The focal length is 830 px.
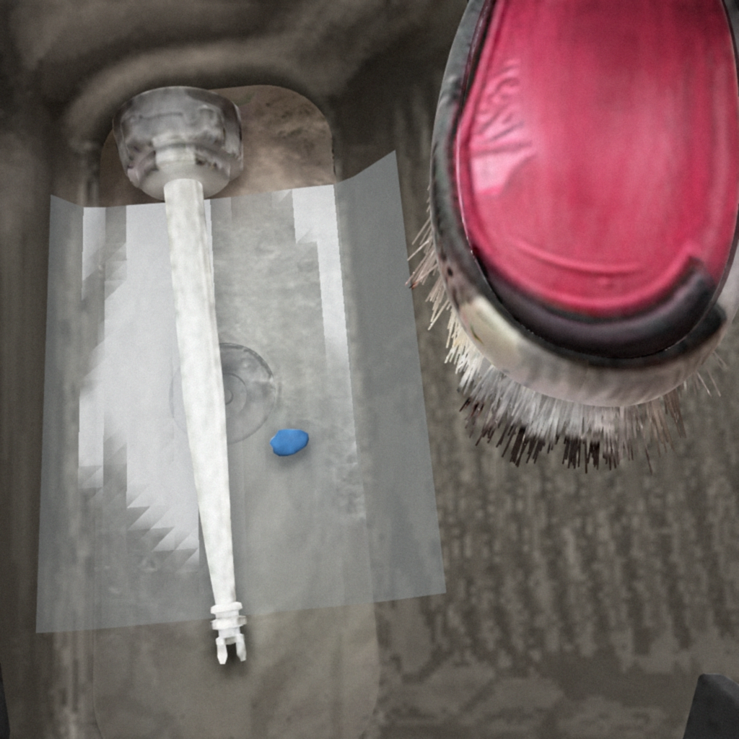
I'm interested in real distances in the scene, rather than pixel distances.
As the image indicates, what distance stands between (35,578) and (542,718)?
11.35 inches

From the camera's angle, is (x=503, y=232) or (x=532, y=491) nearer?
(x=503, y=232)

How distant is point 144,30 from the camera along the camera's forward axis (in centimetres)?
57.3

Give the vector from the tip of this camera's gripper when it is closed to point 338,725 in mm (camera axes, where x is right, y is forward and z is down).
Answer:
(-14, 359, 158)

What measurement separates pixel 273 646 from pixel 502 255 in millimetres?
384

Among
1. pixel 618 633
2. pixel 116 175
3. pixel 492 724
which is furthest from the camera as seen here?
pixel 116 175

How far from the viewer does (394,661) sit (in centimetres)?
47.3

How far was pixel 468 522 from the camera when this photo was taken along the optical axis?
0.45m

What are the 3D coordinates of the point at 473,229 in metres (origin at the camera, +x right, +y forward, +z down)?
(0.020, 0.160, -0.027)

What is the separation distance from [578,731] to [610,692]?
0.079ft

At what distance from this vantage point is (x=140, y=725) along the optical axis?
471mm

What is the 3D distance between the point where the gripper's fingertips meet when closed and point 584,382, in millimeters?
72

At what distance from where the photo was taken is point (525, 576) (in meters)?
0.42

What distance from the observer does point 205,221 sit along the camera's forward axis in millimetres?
533

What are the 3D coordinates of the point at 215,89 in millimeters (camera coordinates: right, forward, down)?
(-112, 603, -205)

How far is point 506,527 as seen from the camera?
43.3 cm

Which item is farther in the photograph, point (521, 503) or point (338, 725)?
point (338, 725)

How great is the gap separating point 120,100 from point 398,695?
448mm

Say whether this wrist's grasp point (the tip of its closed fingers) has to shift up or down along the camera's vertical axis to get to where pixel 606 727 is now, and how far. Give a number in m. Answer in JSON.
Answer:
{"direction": "down", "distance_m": 0.116}

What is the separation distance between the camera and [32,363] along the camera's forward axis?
0.50 m

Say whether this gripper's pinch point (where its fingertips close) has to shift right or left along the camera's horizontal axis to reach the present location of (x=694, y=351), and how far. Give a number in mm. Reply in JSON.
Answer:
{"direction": "right", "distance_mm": 62}

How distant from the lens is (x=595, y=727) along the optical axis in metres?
0.37

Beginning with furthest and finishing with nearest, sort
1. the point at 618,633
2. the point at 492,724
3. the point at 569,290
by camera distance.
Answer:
1. the point at 492,724
2. the point at 618,633
3. the point at 569,290

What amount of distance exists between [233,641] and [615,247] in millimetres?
381

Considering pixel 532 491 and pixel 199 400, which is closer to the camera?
pixel 532 491

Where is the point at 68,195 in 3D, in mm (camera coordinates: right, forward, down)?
(-207, 571, -120)

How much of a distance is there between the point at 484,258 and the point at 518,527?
0.29 meters
